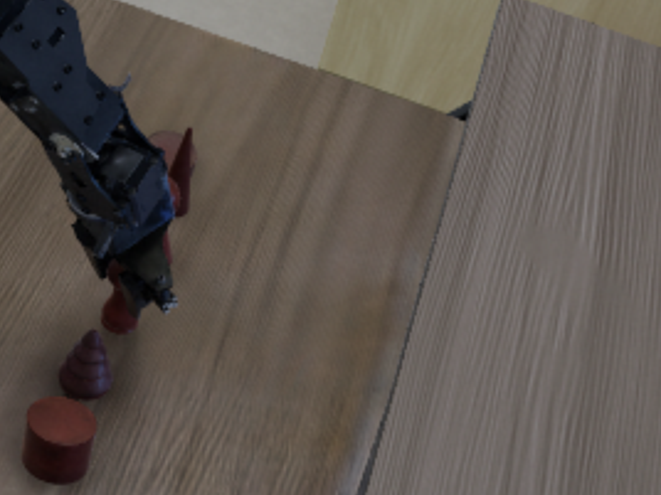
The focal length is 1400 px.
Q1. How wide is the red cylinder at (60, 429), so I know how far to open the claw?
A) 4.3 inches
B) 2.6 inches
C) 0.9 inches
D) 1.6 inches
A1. D

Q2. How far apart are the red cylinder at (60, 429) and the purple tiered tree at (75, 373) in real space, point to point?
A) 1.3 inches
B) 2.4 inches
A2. B

